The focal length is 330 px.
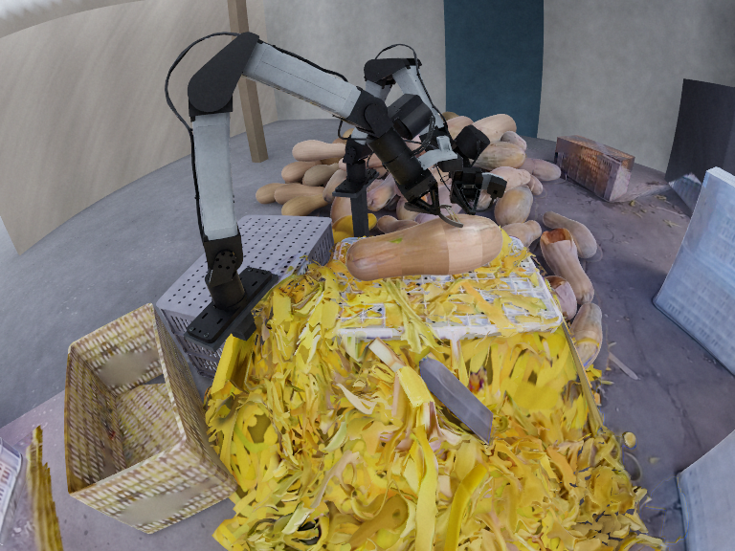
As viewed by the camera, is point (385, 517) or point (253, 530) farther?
point (253, 530)

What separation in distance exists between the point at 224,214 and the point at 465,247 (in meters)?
0.463

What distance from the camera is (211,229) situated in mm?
463

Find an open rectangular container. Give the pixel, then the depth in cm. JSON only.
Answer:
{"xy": [118, 444], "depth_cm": 64.3}

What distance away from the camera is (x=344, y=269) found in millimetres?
766

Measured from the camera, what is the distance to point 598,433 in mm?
636

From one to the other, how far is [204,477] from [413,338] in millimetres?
522

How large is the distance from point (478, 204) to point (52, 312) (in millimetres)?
2238

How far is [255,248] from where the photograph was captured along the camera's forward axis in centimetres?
89.1

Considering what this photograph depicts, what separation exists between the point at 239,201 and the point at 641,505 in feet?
7.322

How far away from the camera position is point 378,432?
0.511m

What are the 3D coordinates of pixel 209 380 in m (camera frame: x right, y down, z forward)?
(-0.476, 0.315, 0.870)

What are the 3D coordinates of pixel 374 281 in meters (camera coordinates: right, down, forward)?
(0.016, 0.014, 0.713)

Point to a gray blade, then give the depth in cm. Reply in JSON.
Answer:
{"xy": [438, 381], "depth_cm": 57.3}

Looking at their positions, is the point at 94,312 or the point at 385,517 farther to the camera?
the point at 94,312

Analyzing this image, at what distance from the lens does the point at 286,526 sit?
47.7cm

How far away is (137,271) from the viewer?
4.392ft

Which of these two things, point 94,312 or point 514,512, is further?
point 94,312

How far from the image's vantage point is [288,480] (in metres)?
0.531
